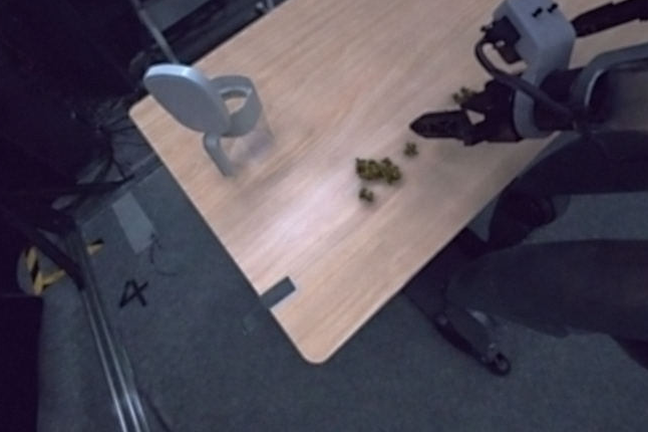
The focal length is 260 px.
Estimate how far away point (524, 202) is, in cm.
51.9
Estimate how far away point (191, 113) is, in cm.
28.5
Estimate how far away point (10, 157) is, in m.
1.163
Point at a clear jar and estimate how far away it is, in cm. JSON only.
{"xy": [176, 87], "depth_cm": 25.2}
